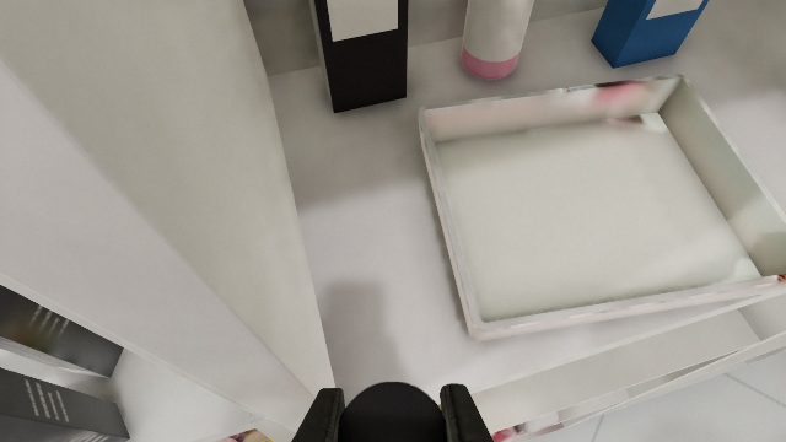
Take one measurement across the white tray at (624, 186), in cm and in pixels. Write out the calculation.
Actual span ≈ 21.2 cm
Edges: (442, 225), (755, 173)
Span in the image = √((755 - 442)² + (225 - 173)²) = 317 px
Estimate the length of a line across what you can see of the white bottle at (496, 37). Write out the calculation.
Actual span ≈ 4.9 cm
Edges: (463, 33), (522, 41)
Span in the image = √((522 - 463)² + (41 - 33)²) = 60 px
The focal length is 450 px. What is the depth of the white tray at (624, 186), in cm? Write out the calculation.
Distance = focal length · actual span / span in the image = 450 · 21.2 / 317 = 30.1 cm
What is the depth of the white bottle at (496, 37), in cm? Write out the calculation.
Distance = focal length · actual span / span in the image = 450 · 4.9 / 60 = 36.8 cm
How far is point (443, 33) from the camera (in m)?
0.42
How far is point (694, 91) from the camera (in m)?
0.33
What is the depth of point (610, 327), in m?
0.28
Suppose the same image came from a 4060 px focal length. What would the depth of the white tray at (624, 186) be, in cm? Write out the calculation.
Distance = focal length · actual span / span in the image = 4060 · 21.2 / 317 = 271.5 cm
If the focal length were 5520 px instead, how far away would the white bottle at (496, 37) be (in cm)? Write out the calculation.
Distance = focal length · actual span / span in the image = 5520 · 4.9 / 60 = 450.8 cm
